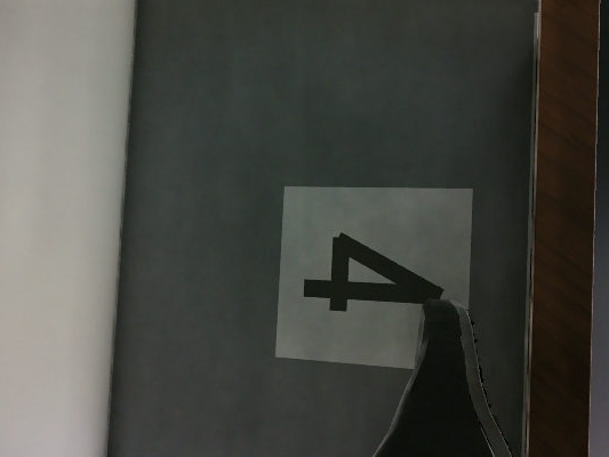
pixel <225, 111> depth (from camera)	18.7 cm.
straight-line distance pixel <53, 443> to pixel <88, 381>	1.9 cm.
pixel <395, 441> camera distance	7.6 cm.
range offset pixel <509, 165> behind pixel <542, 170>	4.0 cm.
